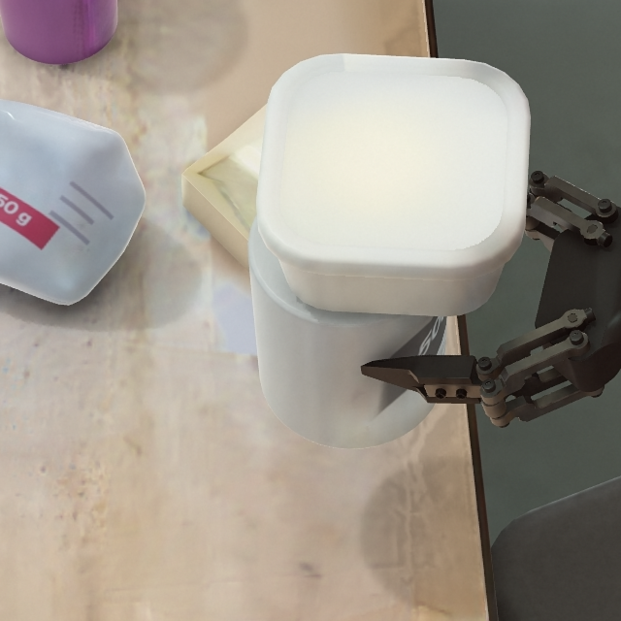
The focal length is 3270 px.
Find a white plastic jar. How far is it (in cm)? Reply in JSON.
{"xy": [398, 247], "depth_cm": 145.1}
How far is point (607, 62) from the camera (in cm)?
304.4
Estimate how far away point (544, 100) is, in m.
3.014
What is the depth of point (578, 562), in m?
2.420
